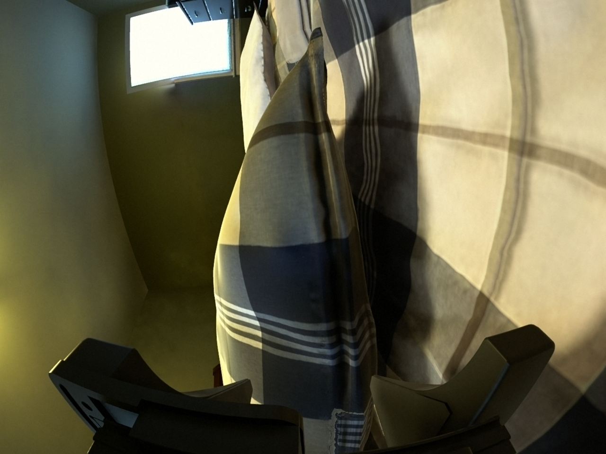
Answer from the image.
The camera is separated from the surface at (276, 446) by 1.2 inches.
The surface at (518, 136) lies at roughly 3.0 inches from the camera.
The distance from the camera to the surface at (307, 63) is 6.2 inches.
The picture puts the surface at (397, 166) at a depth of 7.2 inches.
